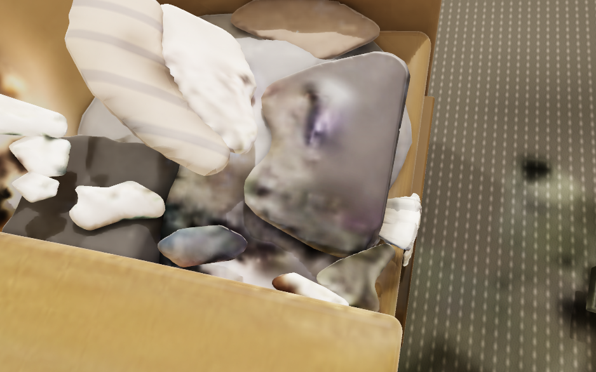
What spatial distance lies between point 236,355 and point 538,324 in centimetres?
81.3

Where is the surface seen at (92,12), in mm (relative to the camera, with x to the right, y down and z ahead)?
(-223, -188, 412)

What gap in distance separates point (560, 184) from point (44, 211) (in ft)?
3.50

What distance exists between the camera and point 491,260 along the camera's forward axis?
84.3cm

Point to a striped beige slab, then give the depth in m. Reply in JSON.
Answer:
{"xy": [138, 85], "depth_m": 0.395}

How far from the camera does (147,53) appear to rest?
0.41 meters

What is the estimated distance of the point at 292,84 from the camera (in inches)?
20.05

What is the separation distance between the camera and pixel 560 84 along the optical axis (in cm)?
100.4

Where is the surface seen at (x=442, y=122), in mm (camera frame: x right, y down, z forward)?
(413, -177, 1034)

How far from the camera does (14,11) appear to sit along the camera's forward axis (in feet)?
1.74

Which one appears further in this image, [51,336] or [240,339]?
[51,336]

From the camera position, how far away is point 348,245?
42.1cm

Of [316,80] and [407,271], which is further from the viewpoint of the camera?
[407,271]

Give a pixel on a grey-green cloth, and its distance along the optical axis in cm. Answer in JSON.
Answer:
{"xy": [354, 275], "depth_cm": 38.0}

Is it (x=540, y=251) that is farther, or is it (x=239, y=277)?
(x=540, y=251)

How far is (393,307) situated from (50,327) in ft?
1.18

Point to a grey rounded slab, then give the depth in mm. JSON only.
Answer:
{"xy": [332, 179], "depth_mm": 446}

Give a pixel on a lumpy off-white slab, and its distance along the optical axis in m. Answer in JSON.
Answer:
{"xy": [198, 41], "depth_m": 0.459}

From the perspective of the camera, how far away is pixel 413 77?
22.67 inches

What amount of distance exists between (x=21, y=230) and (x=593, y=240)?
3.615ft

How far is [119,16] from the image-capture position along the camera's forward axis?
1.351 ft
